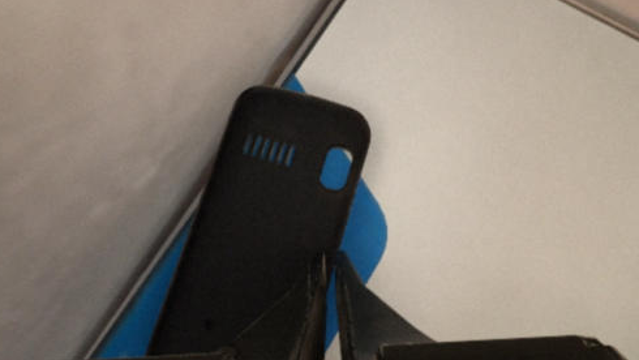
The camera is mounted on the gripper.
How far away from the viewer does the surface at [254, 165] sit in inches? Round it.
7
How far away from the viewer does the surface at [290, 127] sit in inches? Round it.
7
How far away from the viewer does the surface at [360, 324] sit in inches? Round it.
3
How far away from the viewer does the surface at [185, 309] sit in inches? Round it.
6
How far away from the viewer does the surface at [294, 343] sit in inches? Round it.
3
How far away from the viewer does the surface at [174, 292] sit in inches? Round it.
6
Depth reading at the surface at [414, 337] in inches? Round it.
3
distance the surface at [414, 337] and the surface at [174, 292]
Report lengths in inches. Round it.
4
